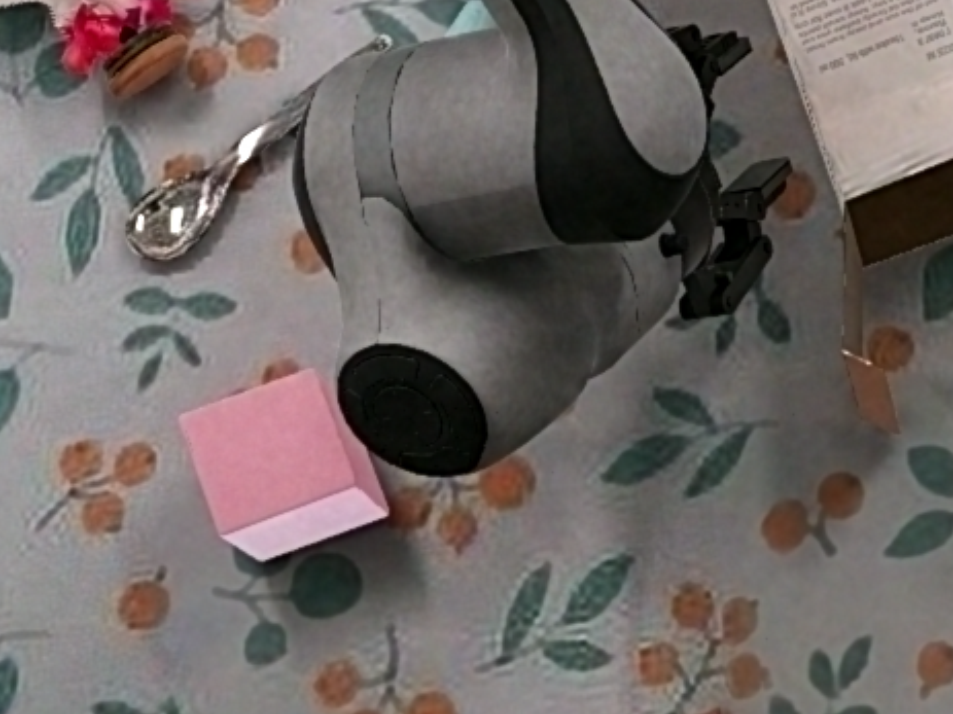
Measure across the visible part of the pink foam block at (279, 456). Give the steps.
Physical size ≈ 8.2 cm
Endpoints: (255, 389), (311, 542)
Apparent size = √((311 − 255)² + (542 − 389)²) = 163 px
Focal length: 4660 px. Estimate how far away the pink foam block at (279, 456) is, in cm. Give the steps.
Distance = focal length × physical size ÷ apparent size = 4660 × 8.2 ÷ 163 = 234.4 cm
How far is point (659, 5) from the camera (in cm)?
235.2
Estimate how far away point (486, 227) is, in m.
1.95
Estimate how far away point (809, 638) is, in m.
2.19
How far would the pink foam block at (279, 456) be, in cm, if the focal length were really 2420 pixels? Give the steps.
Distance = focal length × physical size ÷ apparent size = 2420 × 8.2 ÷ 163 = 121.7 cm
